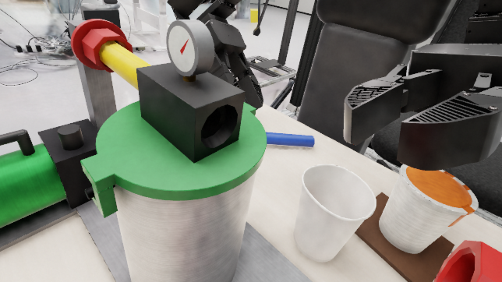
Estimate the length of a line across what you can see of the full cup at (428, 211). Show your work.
Actual span ≈ 10.7 cm
Edge pixels: (412, 253), (445, 171)
Apparent span = sqrt((445 - 412)^2 + (253 - 171)^2) = 88 px
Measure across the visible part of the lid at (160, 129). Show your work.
Actual span ≈ 9.4 cm
Edge pixels: (86, 175), (234, 86)
Apparent span = sqrt((234 - 86)^2 + (175 - 86)^2) = 173 px
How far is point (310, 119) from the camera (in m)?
0.608
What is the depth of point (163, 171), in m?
0.133
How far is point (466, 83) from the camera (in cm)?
17.8
